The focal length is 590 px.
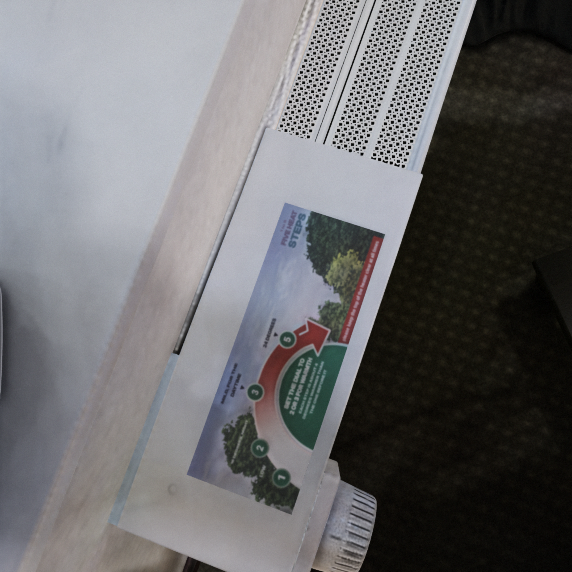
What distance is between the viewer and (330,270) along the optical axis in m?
0.422

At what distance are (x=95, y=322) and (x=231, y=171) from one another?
0.193m

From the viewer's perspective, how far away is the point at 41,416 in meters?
0.250

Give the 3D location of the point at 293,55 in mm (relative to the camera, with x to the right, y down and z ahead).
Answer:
(6, -177, 456)

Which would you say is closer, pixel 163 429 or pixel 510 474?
pixel 163 429

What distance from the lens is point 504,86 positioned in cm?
108.3

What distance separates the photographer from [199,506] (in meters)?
0.403

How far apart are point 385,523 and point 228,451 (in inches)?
25.82

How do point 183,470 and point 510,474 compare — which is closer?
point 183,470

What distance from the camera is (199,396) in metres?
0.415

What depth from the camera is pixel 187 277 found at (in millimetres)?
398

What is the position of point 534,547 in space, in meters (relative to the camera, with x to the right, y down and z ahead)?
(0.397, 0.417, 0.949)

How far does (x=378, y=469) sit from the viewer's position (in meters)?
0.982

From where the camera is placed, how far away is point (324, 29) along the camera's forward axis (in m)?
0.464

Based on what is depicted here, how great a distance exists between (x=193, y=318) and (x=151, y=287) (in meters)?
0.092

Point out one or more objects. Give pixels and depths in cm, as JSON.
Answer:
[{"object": "printed leaflet", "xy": [293, 290], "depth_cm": 42.2}]

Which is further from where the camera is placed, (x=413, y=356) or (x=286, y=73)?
(x=413, y=356)

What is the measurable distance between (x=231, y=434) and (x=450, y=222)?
74.7 cm
